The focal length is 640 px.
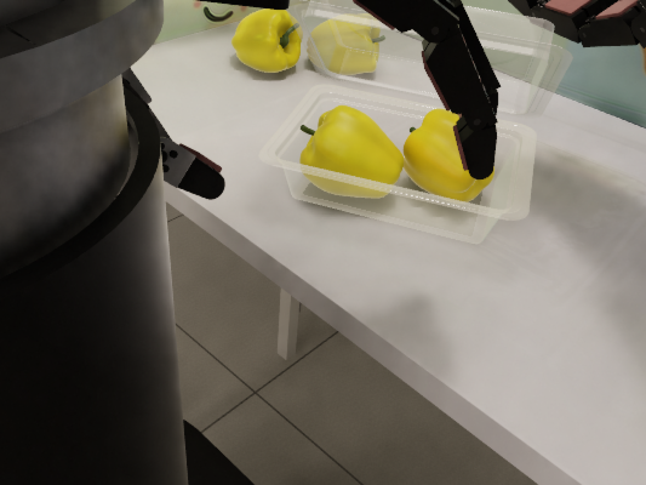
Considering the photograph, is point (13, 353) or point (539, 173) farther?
point (539, 173)

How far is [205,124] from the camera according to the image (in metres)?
0.686

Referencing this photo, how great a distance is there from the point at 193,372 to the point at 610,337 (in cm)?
102.8

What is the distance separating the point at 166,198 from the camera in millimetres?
608

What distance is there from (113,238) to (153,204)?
0.084 feet

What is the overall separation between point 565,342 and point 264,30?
49.4cm

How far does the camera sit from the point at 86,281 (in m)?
0.170

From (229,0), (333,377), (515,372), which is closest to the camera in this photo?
(229,0)

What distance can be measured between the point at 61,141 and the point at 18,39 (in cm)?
3.5

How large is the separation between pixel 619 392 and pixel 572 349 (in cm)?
4.2

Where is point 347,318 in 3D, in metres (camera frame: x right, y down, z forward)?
(0.018, 0.056, 0.479)

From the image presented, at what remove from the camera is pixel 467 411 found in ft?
1.393

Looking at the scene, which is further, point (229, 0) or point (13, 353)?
point (229, 0)

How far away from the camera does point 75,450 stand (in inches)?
7.71

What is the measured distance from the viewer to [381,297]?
0.491 meters

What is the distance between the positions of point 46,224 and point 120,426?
81 millimetres

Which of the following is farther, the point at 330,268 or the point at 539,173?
the point at 539,173

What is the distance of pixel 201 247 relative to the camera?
1692 millimetres

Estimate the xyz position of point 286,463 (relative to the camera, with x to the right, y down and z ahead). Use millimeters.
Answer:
(-68, 415, 1207)

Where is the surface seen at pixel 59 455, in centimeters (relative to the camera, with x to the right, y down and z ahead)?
(-7.9, 6.4, 19.1)

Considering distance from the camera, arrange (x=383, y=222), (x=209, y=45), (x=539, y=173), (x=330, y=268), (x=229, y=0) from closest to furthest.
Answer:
(x=229, y=0)
(x=330, y=268)
(x=383, y=222)
(x=539, y=173)
(x=209, y=45)

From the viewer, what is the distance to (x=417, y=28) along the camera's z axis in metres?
0.324

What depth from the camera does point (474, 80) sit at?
0.339 m
